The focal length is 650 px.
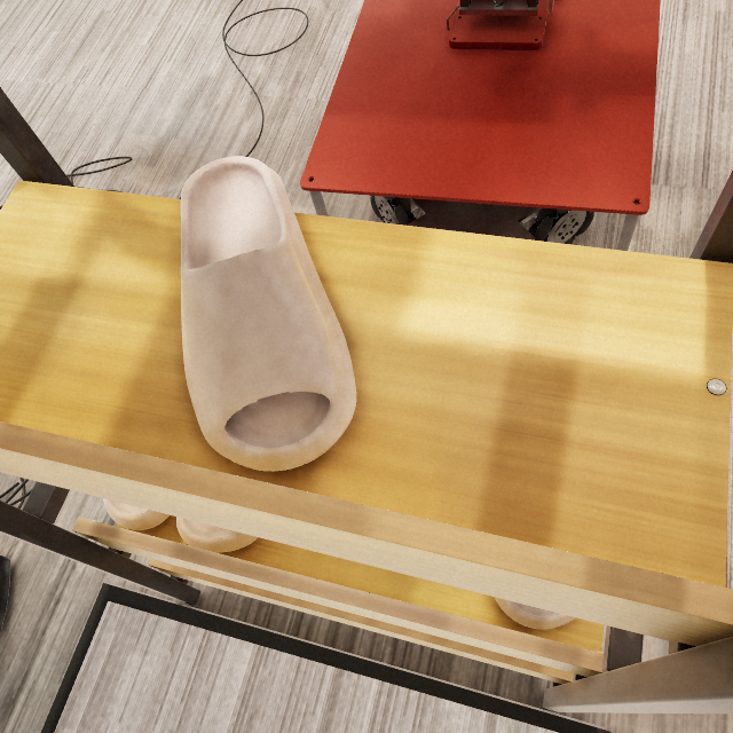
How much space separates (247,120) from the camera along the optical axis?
1.592m

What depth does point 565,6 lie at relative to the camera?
121.7cm

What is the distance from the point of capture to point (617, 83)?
1106 millimetres

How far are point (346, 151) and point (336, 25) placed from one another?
0.786 metres

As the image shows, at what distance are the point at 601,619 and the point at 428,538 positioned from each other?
118 mm

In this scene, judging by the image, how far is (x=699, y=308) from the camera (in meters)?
0.425

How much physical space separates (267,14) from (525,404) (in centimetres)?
173.0

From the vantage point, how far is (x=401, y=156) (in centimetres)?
110.4

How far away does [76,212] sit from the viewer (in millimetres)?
549

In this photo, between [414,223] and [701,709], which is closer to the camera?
[701,709]

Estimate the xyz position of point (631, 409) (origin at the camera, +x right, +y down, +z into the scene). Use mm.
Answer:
(164, 27, 401)

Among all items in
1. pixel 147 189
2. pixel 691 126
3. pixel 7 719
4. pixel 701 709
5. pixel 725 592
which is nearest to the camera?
pixel 725 592

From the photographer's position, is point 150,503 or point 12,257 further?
point 12,257

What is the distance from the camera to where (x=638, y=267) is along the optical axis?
0.445 metres

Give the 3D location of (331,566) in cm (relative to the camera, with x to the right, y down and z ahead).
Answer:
(-4.1, 23.2, 75.3)

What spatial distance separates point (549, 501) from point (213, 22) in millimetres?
1834

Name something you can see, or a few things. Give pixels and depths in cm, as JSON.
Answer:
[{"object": "grey slipper", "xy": [258, 330], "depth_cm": 40.3}]

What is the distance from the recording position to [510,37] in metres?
1.179
